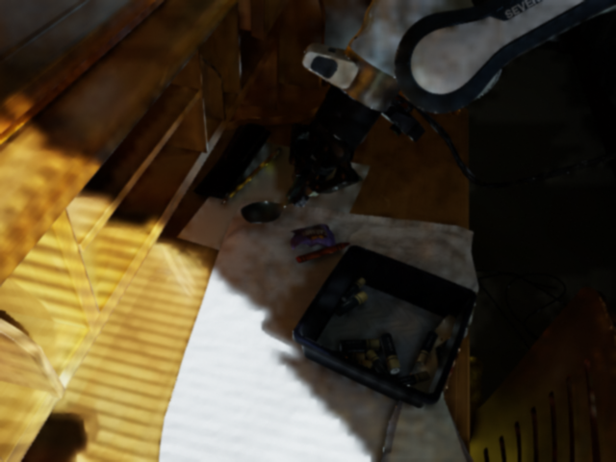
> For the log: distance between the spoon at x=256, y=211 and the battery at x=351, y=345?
About 9.6 inches.
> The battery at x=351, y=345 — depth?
Depth: 25.3 inches.
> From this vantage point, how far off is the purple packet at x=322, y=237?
30.5 inches from the camera.
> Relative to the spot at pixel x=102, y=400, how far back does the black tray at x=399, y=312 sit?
4.1 inches behind.
